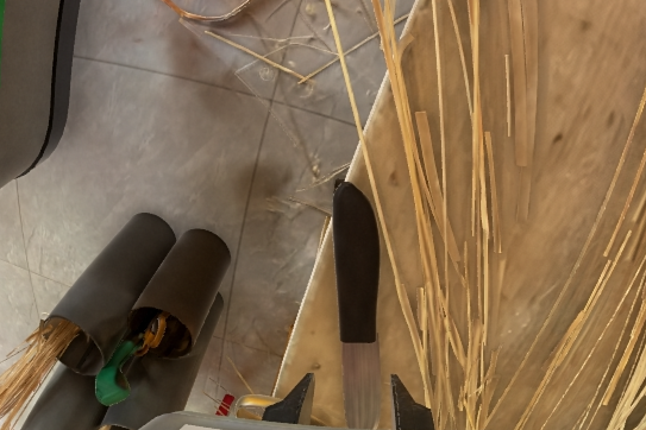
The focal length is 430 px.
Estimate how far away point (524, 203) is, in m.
0.206
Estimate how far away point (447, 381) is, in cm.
28.2
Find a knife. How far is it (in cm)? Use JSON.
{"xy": [351, 251], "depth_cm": 20.7}
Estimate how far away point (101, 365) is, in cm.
51.5
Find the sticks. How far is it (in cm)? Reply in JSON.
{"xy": [49, 352], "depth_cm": 46.3}
